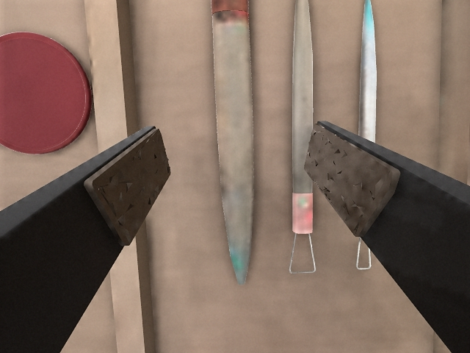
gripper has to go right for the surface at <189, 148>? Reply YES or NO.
NO
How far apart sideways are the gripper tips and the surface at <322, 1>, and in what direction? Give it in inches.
It comes to 2.7 in to the right.
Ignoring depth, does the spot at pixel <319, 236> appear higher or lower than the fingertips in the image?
The spot at pixel <319, 236> is lower in the image.
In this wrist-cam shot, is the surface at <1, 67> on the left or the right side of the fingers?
Left.
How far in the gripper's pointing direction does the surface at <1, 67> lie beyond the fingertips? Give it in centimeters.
Estimated 7.4 cm.
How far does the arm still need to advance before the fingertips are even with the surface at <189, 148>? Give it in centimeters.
4.8 cm ahead.
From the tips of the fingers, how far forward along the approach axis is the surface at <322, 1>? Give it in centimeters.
9.9 cm more.
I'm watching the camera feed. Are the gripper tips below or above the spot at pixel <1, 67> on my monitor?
In the image, the gripper tips are below the spot at pixel <1, 67>.
